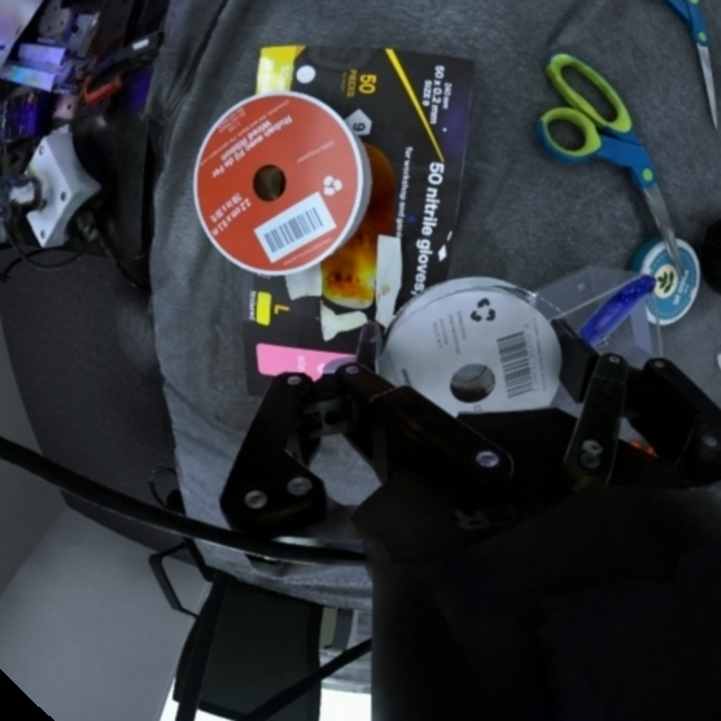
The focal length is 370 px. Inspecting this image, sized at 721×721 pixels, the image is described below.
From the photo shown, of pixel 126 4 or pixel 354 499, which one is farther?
pixel 354 499

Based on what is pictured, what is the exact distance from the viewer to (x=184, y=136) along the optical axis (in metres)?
0.229

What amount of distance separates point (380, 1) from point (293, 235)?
200mm

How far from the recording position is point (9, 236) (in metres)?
0.278

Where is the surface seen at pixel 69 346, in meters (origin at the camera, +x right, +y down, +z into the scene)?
(-1.286, -0.010, 1.261)

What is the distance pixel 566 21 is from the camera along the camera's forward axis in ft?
0.517

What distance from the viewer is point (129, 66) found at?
0.603 feet

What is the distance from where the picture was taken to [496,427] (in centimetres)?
9.2

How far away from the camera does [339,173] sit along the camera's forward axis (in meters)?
0.160

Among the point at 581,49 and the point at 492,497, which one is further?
the point at 581,49

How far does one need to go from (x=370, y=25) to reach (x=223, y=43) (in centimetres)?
11.5

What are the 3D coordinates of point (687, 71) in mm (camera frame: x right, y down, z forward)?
(288, -245, 150)

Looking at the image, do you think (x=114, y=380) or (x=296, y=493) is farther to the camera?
(x=114, y=380)

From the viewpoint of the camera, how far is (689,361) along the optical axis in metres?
0.275

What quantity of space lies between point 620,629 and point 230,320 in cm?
31.9

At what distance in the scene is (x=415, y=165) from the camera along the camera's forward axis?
0.601 ft

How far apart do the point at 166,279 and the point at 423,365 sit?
0.847 ft
